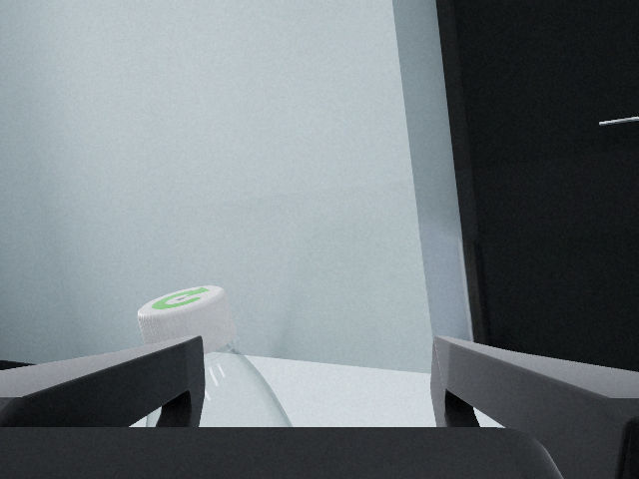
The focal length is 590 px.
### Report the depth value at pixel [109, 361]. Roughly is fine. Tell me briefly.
About 3 in from the camera.

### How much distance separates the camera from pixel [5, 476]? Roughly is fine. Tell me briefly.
Somewhere near 2 in.

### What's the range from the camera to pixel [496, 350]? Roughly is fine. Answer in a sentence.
It's about 4 in away.

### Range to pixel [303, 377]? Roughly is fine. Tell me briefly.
About 31 in from the camera.

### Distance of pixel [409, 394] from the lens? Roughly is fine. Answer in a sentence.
The depth is 27 in.

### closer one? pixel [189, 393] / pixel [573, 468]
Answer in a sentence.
Pixel [573, 468] is the nearer one.

